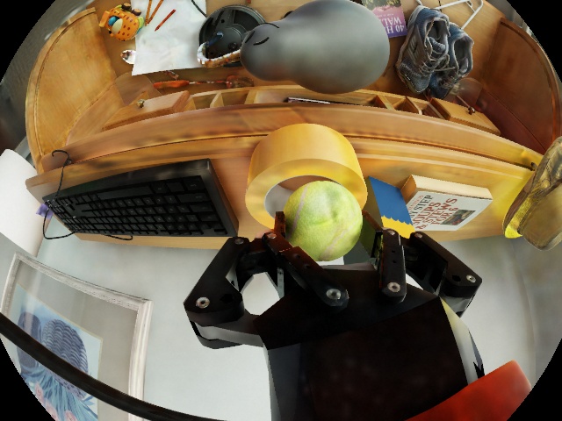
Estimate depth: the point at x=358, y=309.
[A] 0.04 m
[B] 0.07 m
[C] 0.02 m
[B] 0.07 m
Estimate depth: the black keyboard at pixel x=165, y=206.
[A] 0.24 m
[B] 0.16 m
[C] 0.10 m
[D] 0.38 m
[A] 0.24 m
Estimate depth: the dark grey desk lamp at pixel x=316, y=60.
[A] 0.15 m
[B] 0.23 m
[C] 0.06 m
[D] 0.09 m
[A] 0.15 m
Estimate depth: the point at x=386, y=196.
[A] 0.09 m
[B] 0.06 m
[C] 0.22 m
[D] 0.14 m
[C] 0.22 m
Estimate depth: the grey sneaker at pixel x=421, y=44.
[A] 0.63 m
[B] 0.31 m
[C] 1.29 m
[B] 0.31 m
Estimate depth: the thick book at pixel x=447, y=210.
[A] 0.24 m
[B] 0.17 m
[A] 0.24 m
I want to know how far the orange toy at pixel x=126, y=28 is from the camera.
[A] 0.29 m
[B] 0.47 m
[A] 0.29 m
